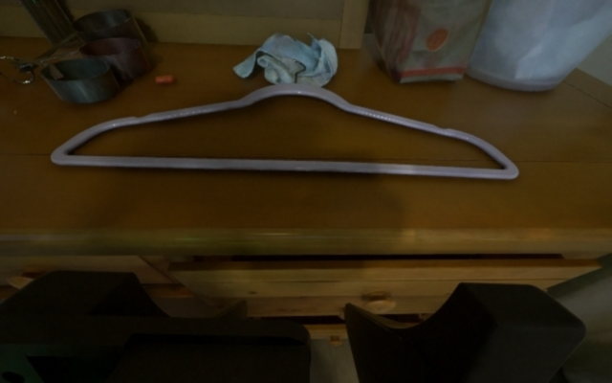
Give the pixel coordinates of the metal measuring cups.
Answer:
(116, 45)

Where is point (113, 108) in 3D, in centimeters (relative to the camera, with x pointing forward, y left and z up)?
(25.8, 22.7, 9.8)

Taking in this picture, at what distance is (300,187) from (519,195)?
19.6 centimetres

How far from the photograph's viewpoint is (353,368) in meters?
0.799

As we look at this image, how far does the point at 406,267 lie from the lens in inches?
10.38

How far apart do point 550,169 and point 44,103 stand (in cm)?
56.1

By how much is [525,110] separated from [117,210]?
1.553 ft

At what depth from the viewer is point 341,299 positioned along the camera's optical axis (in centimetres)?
33.3

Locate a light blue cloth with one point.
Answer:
[320,69]

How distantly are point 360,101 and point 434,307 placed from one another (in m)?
0.507

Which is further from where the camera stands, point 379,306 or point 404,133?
point 379,306

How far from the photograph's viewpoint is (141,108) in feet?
0.855

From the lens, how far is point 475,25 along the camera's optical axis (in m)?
0.270

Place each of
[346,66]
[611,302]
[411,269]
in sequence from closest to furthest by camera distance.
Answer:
[411,269] → [346,66] → [611,302]

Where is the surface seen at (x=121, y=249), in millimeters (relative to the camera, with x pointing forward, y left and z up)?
(169, 142, -45)

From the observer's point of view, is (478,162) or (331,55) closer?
(478,162)

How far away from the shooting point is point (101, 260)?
0.294 m

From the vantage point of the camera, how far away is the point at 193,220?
0.167m

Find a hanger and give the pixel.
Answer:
(64, 158)

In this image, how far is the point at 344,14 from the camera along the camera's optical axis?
1.226 feet
